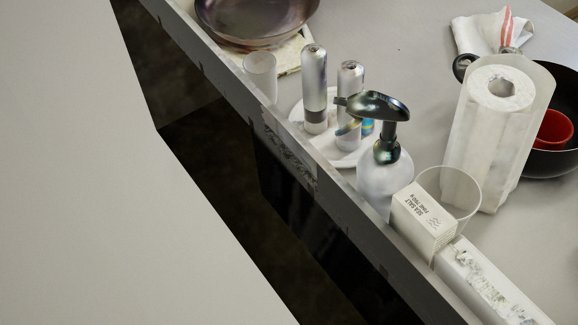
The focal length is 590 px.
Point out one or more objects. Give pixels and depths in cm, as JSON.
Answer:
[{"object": "grinder", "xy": [312, 124], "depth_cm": 122.8}, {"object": "white paper towel roll", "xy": [514, 117], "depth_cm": 89.9}]

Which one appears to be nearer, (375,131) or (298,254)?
(375,131)

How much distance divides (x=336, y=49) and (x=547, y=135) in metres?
0.515

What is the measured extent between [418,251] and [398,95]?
1.503ft

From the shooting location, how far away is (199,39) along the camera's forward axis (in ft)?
4.358

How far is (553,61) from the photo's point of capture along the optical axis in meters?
1.349

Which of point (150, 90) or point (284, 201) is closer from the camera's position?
point (284, 201)

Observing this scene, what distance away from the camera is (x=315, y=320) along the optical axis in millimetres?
1959

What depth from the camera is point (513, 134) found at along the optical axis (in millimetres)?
932

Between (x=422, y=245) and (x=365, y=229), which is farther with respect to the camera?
(x=365, y=229)

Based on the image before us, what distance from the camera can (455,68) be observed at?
119.6 centimetres

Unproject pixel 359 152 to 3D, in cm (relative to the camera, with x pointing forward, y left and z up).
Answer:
(121.6, -14.6, 2.1)

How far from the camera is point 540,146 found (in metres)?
1.119

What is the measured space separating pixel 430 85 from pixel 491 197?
353 mm

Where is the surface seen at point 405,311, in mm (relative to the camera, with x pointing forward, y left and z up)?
(1501, -297, -381)

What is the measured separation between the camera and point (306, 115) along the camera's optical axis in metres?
1.219

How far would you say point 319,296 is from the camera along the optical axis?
6.597 feet

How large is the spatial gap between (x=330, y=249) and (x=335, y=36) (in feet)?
2.171
